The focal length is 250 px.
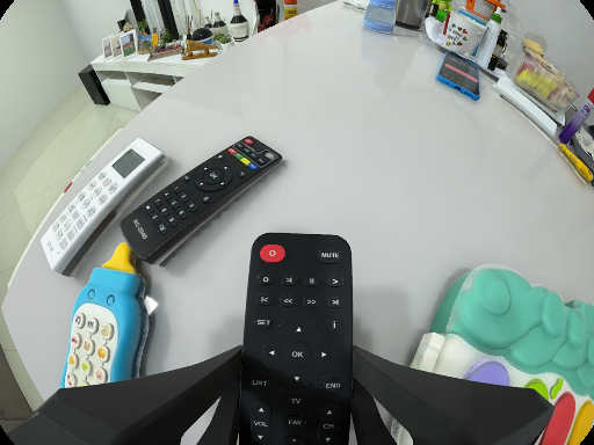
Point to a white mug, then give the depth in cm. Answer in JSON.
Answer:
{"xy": [464, 29], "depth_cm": 31.2}

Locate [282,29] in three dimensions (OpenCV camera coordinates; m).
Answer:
(-0.030, -0.395, 0.399)

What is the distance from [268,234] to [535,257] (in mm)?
270

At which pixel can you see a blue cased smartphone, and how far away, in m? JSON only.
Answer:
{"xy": [464, 71], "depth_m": 0.329}

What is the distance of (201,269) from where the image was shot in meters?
0.172

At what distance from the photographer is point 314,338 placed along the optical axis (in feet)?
0.266

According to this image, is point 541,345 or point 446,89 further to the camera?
point 446,89

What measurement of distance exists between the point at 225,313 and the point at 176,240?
62 millimetres

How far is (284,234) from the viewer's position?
10.1cm

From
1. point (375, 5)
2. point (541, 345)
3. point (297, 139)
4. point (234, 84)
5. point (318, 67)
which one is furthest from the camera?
point (375, 5)

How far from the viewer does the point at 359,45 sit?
14.16 inches

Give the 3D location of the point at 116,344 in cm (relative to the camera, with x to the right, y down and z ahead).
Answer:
(-11.5, 7.8, 11.6)

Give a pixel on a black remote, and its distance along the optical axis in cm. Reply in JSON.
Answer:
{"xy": [284, 303], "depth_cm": 8.7}

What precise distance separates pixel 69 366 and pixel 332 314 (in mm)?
189

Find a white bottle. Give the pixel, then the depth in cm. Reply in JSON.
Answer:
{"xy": [492, 33], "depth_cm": 28.9}

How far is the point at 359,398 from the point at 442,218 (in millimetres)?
174

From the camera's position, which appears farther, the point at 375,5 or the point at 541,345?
the point at 375,5

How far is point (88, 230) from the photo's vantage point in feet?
0.528

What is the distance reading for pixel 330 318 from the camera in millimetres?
85

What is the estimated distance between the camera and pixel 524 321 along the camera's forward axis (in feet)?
0.369

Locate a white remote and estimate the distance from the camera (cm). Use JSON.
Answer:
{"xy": [98, 205], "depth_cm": 17.0}

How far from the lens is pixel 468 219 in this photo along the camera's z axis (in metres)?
0.192
